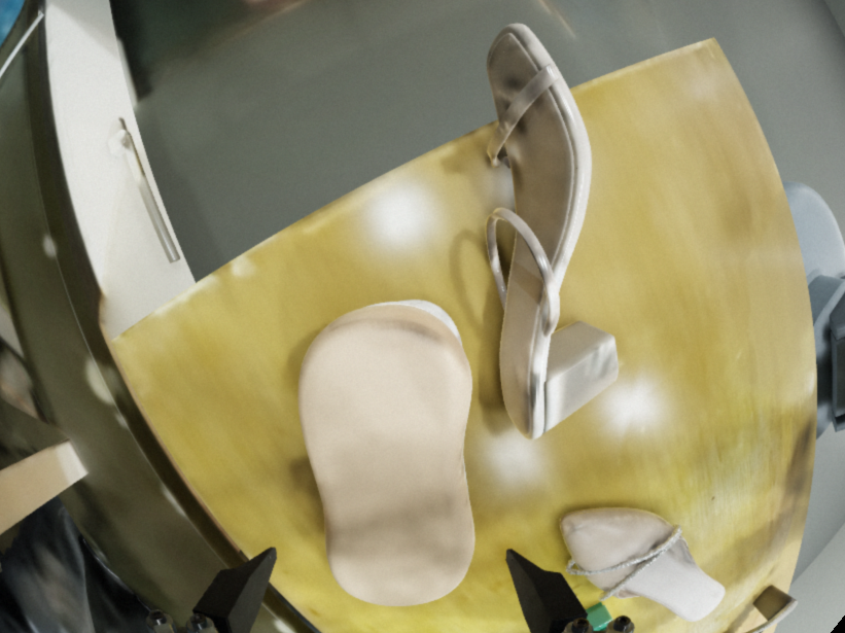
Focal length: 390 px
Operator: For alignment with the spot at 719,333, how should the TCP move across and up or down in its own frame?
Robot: Right 300 mm, up 85 mm.
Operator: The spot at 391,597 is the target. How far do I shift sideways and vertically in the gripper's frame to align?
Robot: Left 3 mm, down 129 mm.
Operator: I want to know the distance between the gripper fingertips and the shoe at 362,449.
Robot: 62 mm.
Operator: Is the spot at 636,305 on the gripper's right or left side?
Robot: Right.
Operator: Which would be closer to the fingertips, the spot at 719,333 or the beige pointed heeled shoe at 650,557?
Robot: The beige pointed heeled shoe at 650,557.
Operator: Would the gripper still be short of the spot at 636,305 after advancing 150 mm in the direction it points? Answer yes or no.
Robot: No.
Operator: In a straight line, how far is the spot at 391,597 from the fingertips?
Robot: 169 mm.
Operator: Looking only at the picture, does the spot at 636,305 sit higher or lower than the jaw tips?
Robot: Higher.
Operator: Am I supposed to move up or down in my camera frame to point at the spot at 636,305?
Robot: Up.
